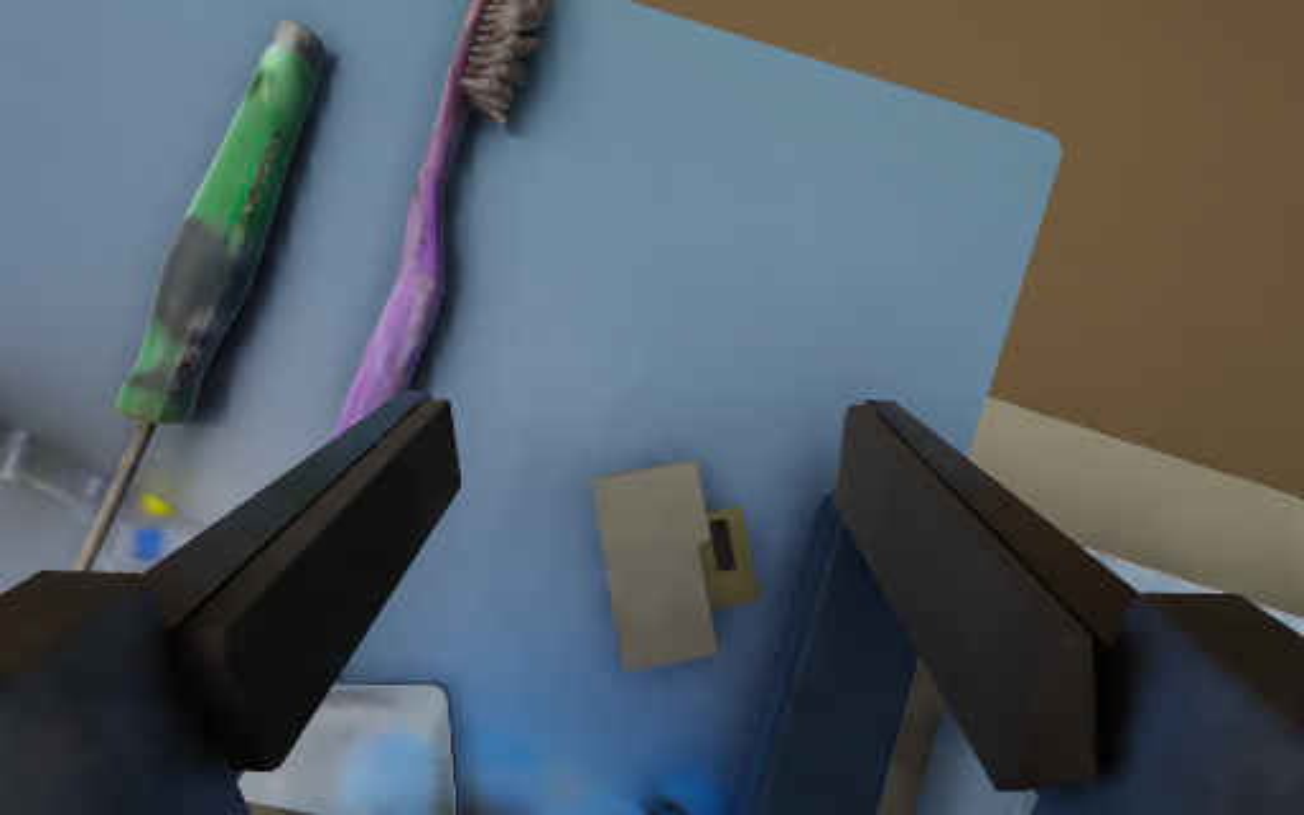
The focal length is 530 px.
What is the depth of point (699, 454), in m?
0.12
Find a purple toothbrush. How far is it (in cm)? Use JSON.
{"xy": [497, 42], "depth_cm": 11.6}
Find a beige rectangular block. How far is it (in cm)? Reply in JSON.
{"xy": [640, 528], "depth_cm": 11.5}
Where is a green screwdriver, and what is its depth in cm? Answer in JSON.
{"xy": [245, 159], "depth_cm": 11.3}
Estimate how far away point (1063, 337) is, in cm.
12.4
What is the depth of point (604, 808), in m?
0.11
